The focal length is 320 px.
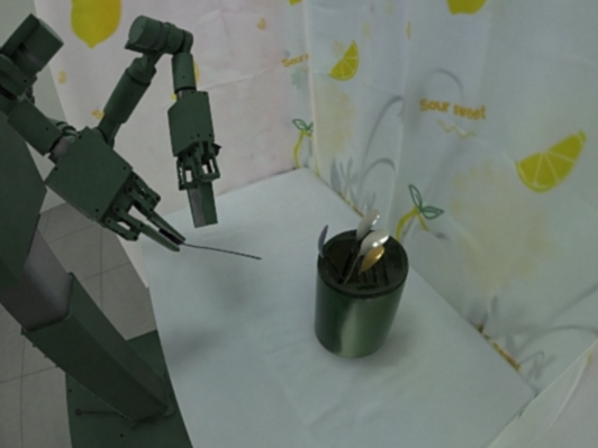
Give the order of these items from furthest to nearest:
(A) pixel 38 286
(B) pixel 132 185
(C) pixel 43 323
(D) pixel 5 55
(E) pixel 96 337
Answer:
1. (E) pixel 96 337
2. (C) pixel 43 323
3. (A) pixel 38 286
4. (B) pixel 132 185
5. (D) pixel 5 55

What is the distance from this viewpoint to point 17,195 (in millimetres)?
415

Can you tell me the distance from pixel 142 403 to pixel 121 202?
705 mm

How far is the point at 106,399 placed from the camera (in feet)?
2.29

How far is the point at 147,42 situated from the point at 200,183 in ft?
0.89

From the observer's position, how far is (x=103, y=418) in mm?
824

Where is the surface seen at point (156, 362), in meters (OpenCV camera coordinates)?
(-0.502, 0.494, 1.008)

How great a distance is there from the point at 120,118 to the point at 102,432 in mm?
976

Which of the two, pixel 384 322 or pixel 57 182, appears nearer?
pixel 57 182

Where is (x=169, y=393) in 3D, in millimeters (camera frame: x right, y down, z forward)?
(-422, 558, 906)

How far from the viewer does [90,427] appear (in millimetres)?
791

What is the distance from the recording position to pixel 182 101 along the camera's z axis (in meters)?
0.51

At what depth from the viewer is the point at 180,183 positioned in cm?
55.6

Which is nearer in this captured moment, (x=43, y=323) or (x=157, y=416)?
(x=43, y=323)

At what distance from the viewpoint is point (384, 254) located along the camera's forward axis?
50.5 cm

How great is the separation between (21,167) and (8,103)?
0.25 meters

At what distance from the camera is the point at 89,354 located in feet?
1.93

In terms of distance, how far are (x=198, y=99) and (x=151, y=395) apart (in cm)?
80.7

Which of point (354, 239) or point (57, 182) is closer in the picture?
point (57, 182)

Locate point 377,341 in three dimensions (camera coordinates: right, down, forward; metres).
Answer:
(0.140, 0.213, 0.548)

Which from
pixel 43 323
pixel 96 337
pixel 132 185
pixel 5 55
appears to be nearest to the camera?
pixel 5 55

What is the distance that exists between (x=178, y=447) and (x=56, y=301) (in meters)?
0.60

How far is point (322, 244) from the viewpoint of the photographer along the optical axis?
1.546 ft
